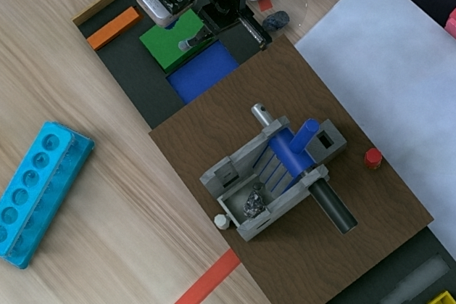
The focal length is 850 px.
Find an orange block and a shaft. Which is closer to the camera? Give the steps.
Orange block: pixel (118, 28), depth ≈ 99.5 cm
Shaft: pixel (316, 190), depth ≈ 77.8 cm
Comparison: 77.8 < 99.5
Closer to the camera: shaft
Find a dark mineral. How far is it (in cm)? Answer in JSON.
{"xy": [276, 19], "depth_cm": 98.1}
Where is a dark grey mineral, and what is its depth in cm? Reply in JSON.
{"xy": [257, 207], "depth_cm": 85.4}
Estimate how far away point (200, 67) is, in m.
0.988
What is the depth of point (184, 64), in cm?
98.8
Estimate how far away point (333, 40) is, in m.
0.993
